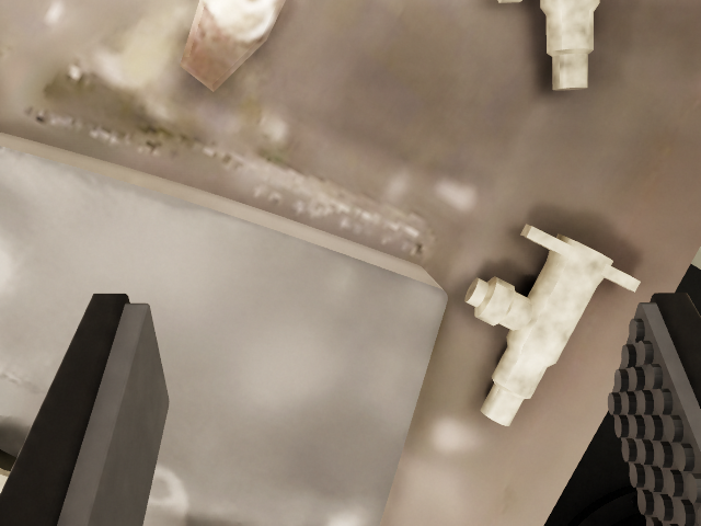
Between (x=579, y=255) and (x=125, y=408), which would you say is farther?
(x=579, y=255)

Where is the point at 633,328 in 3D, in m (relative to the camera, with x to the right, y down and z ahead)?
(0.037, 0.008, 0.109)

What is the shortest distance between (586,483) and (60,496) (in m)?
0.609

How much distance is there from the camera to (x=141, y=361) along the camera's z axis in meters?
0.106

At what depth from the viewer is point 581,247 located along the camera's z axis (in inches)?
8.06

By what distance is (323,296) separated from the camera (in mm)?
176

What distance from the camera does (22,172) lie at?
16.9 centimetres

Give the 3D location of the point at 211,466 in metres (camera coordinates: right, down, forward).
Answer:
(-0.030, 0.043, 0.178)

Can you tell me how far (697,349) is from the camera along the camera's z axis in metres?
0.101

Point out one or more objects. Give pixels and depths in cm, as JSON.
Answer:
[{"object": "valve fitting", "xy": [577, 30], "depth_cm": 19.9}]

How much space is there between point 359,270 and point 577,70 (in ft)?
0.249

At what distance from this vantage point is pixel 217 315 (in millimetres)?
175

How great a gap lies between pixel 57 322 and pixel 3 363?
1.4 cm

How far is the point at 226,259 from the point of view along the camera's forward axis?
0.174m

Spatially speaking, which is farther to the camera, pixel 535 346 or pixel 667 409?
pixel 535 346

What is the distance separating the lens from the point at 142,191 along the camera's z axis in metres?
0.171

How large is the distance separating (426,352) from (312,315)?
0.084 ft

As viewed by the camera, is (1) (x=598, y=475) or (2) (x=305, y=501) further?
(1) (x=598, y=475)
